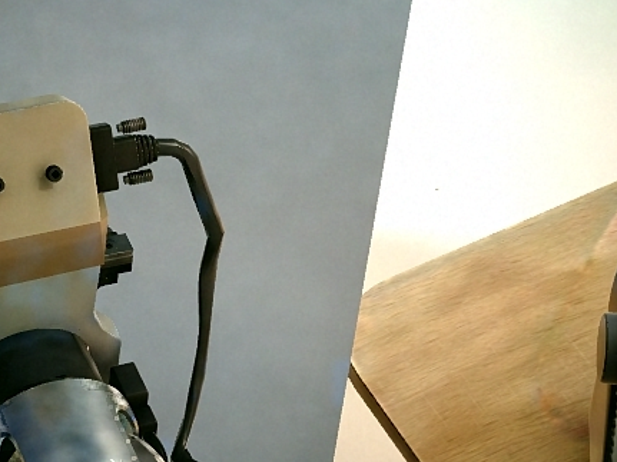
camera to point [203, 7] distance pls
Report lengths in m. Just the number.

1.35

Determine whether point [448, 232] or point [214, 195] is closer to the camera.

point [214, 195]

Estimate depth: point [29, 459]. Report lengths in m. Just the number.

1.17

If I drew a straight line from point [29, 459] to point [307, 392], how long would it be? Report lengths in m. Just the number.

0.40

